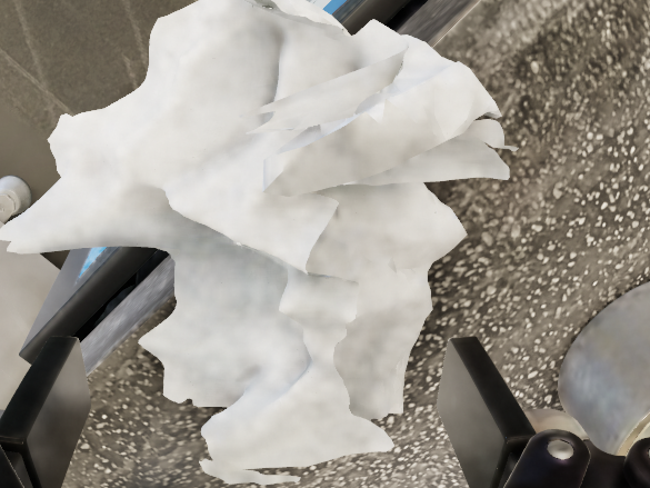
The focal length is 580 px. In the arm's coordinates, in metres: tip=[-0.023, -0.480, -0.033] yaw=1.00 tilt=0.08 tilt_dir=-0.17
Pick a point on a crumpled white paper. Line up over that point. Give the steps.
Crumpled white paper: at (298, 357)
Spot straight below the gripper: (260, 286)
Offset right in the image ≈ 0.011 m
Offset up in the image ≈ -0.019 m
Image right, in the arm's axes = (cos(yaw), sin(yaw)) = (cos(1.00), sin(1.00)) = (0.540, 0.841)
Image up, in the arm's axes = (-sin(yaw), cos(yaw)) = (-0.841, 0.540)
Move = offset right · image right + offset up · image up = 0.011 · (0.540, 0.841) + (-0.019) · (-0.841, 0.540) = (0.022, -0.001) m
Goal = tip + move = (-0.023, -0.480) + (0.022, -0.001) = (-0.001, -0.481) m
Distance to move = √(0.022² + (-0.001)²) = 0.022 m
Lined up before the move (within 0.02 m)? 0.022 ≥ 0.02, so no
